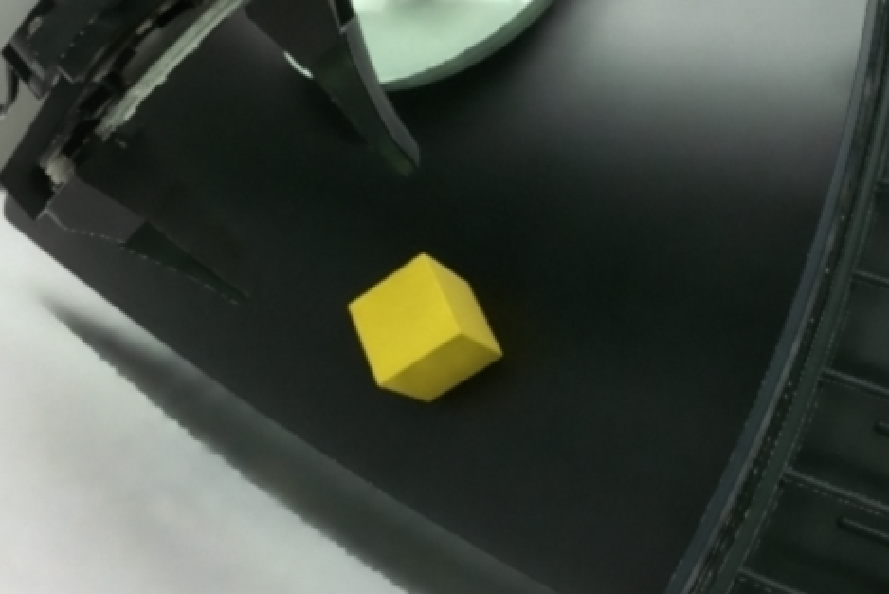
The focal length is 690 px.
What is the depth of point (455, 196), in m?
0.28
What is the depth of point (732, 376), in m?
0.21
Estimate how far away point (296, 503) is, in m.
0.36
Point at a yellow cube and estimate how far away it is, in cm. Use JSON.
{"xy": [417, 338], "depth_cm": 22.7}
